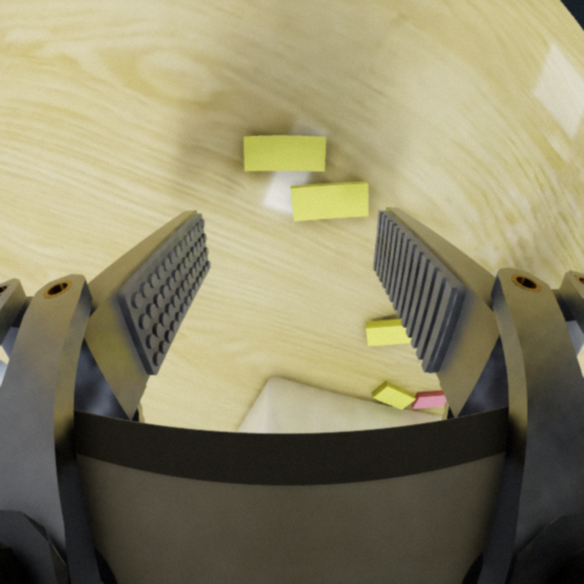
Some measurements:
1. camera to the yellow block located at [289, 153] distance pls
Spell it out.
One hundred forty-nine millimetres
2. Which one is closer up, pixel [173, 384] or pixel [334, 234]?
Pixel [334, 234]
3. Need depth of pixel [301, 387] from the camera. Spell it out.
Two hundred fifty millimetres
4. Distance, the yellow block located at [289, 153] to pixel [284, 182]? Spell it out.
Twenty millimetres
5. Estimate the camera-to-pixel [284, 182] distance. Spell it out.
One hundred sixty-five millimetres
